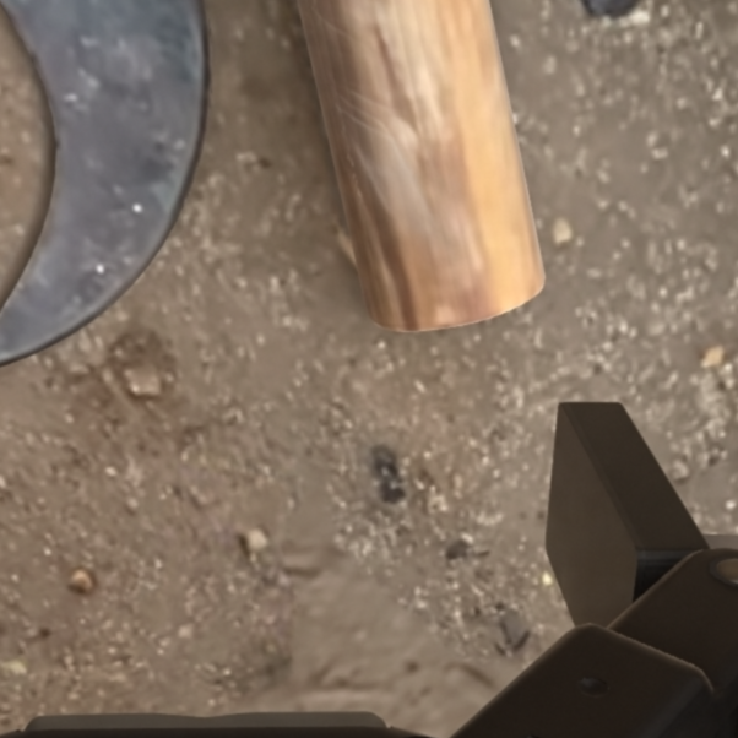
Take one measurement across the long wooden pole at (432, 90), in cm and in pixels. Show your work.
Real span ≈ 6.4 cm
Endpoints: (322, 112), (505, 76)
Span in pixels = √((505 − 322)² + (112 − 76)²) = 187 px
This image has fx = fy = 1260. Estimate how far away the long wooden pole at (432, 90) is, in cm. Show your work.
Distance = focal length × real span / span in pixels = 1260 × 6.4 / 187 = 43.1 cm
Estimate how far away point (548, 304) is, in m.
0.51
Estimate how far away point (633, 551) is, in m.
0.13
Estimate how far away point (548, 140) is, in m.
0.49
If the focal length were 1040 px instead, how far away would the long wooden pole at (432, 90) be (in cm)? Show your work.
Distance = focal length × real span / span in pixels = 1040 × 6.4 / 187 = 35.6 cm
